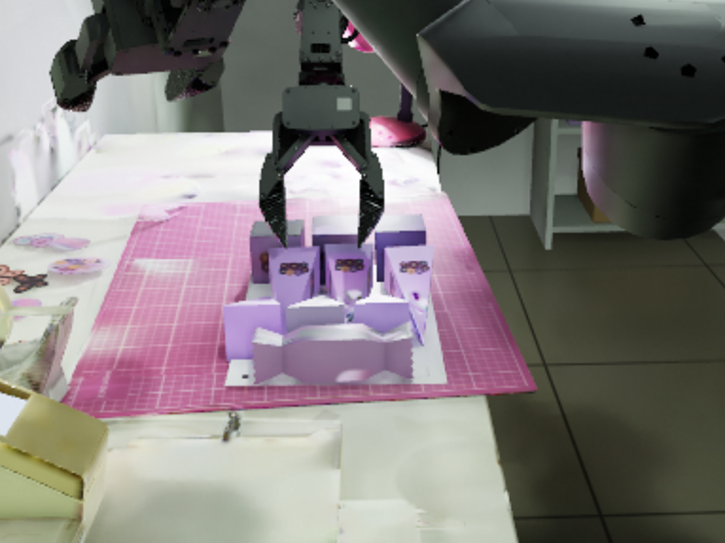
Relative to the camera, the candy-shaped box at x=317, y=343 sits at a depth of ninety-three centimetres.
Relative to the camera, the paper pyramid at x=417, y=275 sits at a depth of one hundred nine centimetres.
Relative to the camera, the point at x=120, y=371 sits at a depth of ninety-nine centimetres.
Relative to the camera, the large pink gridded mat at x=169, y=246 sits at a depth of one hundred thirty centimetres.
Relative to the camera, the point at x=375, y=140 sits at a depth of one hundred seventy-one centimetres.
